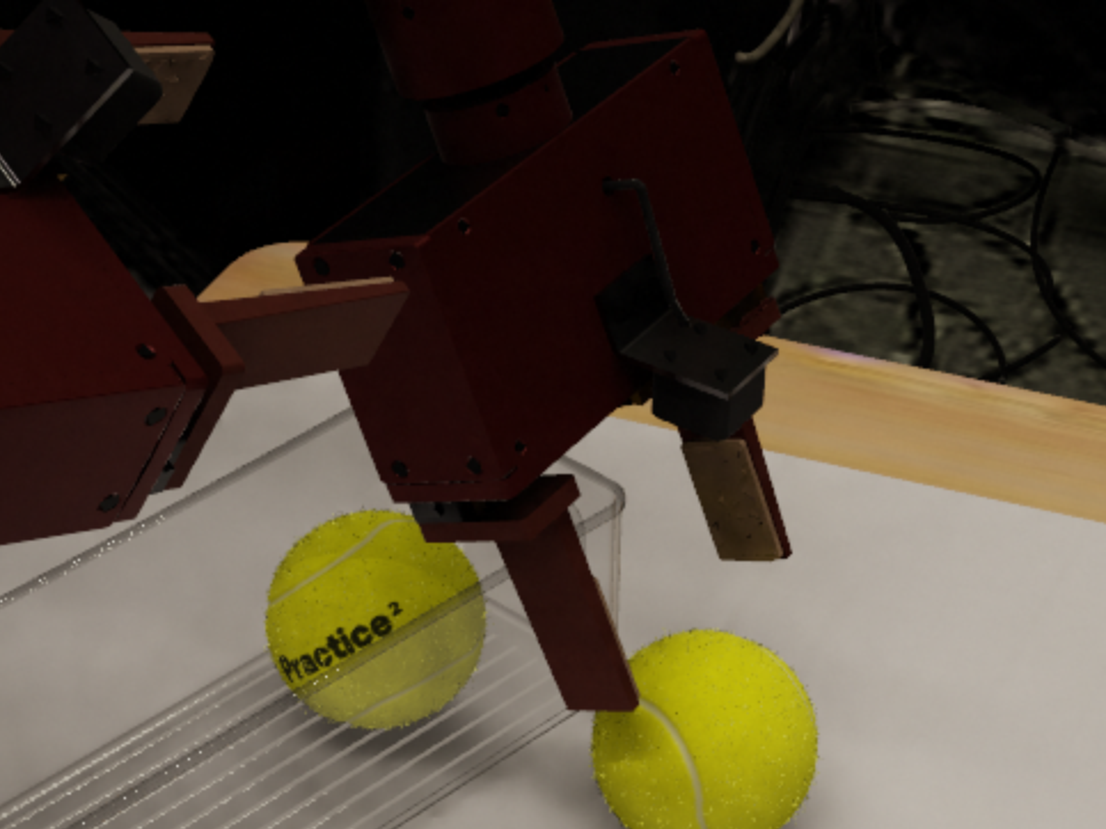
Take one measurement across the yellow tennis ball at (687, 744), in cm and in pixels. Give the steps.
Physical span ≈ 6.7 cm
Edges: (589, 744), (822, 744)
Apparent span = 822 − 589 = 233 px
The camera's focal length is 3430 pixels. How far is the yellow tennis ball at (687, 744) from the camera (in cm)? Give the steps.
Depth = focal length × physical span ÷ apparent span = 3430 × 6.7 ÷ 233 = 98.6 cm
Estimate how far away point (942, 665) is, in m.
1.088
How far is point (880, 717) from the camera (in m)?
1.066
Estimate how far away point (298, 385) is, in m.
1.210
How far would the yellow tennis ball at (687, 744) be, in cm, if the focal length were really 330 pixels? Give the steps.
Depth = focal length × physical span ÷ apparent span = 330 × 6.7 ÷ 233 = 9.5 cm
